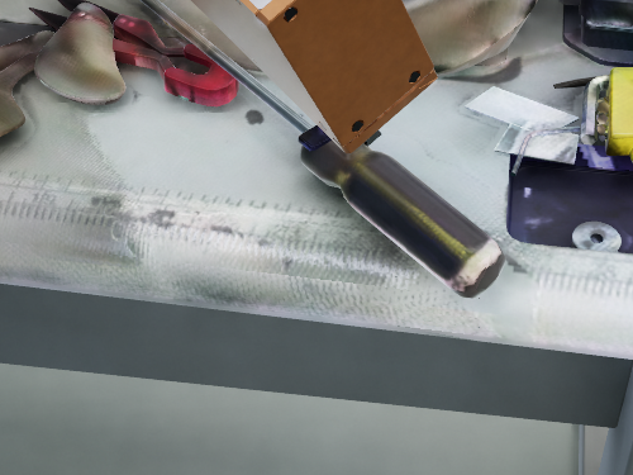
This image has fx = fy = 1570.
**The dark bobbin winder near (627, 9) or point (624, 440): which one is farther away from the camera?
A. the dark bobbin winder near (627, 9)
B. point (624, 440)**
B

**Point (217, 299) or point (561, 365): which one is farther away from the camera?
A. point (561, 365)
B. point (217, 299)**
A

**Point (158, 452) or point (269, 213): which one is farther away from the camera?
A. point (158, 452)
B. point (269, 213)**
A

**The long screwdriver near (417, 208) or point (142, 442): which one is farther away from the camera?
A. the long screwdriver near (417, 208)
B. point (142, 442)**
B

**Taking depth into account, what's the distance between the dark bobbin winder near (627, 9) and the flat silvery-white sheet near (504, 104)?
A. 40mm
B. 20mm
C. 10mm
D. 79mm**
D

